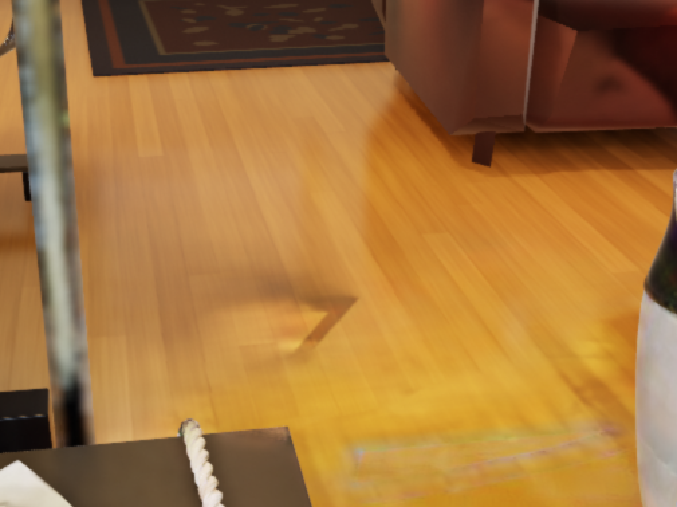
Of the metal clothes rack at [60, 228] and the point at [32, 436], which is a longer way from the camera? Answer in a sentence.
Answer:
When the metal clothes rack at [60, 228] and the point at [32, 436] are compared by camera distance, the farther is the point at [32, 436].
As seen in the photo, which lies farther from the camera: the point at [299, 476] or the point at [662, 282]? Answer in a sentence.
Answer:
In this photo, of the point at [299, 476] and the point at [662, 282], the more distant one is the point at [662, 282].
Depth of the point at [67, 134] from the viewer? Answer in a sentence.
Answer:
Seen from the camera, the point at [67, 134] lies at a depth of 524 mm.
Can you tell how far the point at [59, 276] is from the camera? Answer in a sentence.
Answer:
In camera coordinates, the point at [59, 276] has a depth of 552 mm.
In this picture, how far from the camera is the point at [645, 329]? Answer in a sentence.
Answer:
Along the camera's viewing axis, the point at [645, 329] is 1089 mm out.
